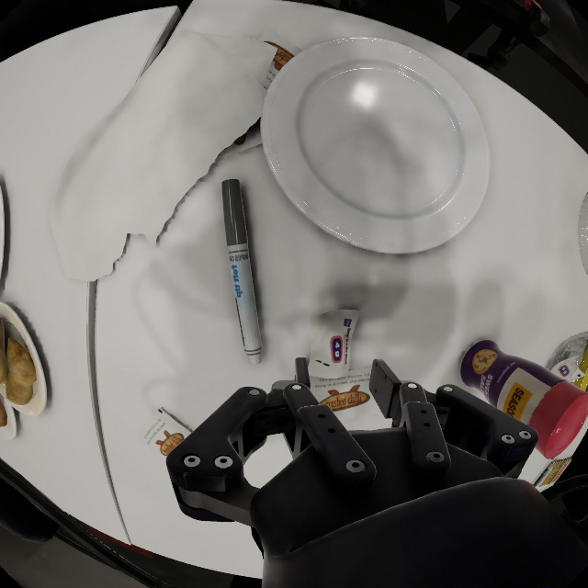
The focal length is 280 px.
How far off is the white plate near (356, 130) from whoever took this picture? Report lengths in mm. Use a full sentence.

The camera sees the white plate near (356, 130) at a depth of 178mm.

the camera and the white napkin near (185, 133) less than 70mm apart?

no

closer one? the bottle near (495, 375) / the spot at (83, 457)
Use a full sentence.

Between the bottle near (495, 375) and the spot at (83, 457), the lens is nearest to the bottle near (495, 375).

